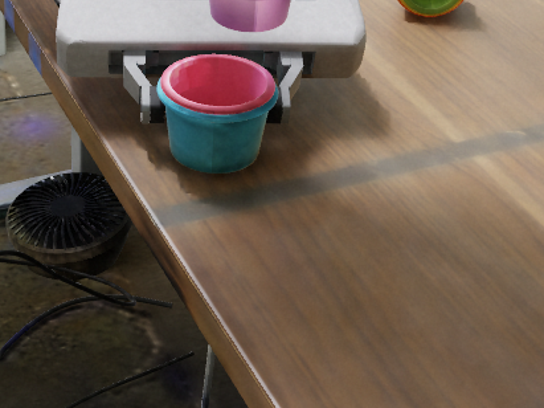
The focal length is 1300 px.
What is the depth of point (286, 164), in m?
0.81
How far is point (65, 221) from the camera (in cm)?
209.1
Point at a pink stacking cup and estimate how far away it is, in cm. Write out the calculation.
Pixel: (232, 96)
Endpoints: (160, 84), (275, 84)
Apparent span = 275 − 160 = 115 px
Real span ≈ 7.1 cm
Distance from the camera = focal length × real span / apparent span = 1300 × 7.1 / 115 = 80.3 cm
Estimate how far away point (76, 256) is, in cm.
203.8
